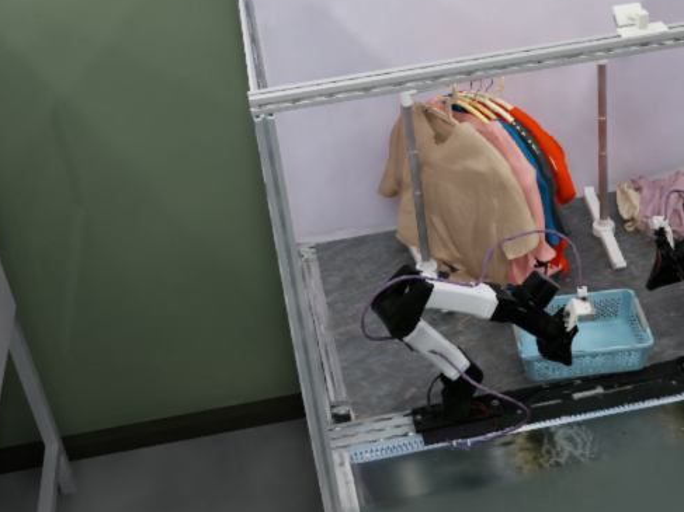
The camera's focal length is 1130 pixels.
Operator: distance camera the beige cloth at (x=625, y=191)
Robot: 3.05 metres.
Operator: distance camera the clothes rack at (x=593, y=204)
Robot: 3.08 metres.
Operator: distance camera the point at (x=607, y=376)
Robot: 2.54 metres.
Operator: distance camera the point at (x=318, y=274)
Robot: 3.03 metres.
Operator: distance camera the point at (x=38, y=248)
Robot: 3.24 metres.
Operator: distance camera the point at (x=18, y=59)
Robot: 2.91 metres.
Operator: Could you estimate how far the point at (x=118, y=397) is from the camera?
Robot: 3.59 metres.
